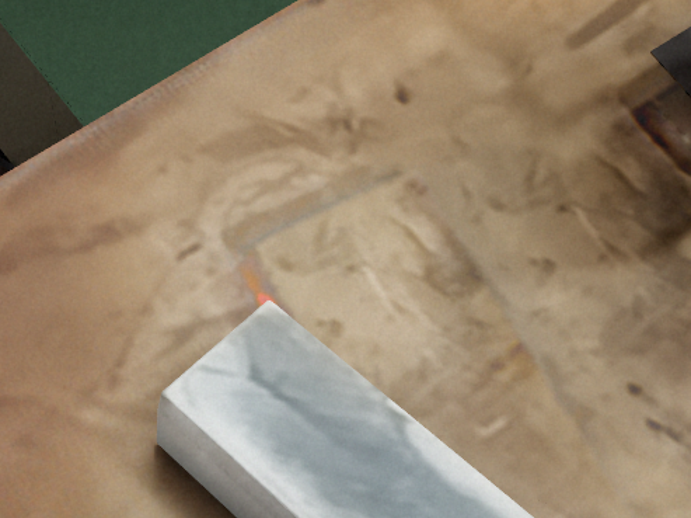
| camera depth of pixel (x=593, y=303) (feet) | 4.3 |
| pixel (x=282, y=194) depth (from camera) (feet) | 4.4 |
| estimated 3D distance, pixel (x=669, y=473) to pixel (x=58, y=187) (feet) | 0.9 |
